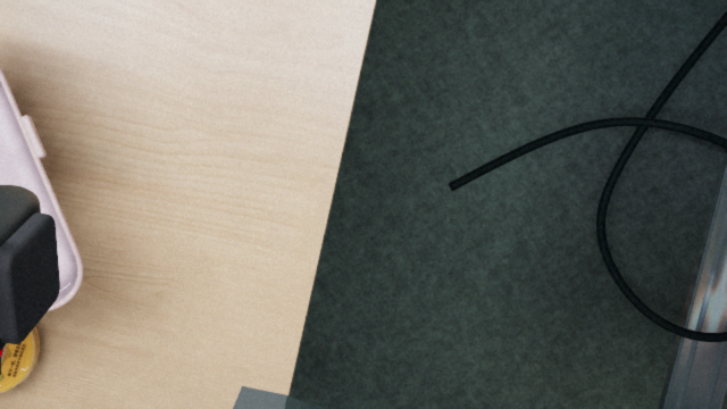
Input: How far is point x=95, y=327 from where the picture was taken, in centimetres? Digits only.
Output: 64.0
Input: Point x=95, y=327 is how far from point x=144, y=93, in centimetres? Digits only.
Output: 18.4
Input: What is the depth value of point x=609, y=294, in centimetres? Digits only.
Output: 120.3
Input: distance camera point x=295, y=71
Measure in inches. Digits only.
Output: 24.5
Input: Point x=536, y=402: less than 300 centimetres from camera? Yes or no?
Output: Yes.
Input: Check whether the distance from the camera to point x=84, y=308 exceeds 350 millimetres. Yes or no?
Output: Yes.
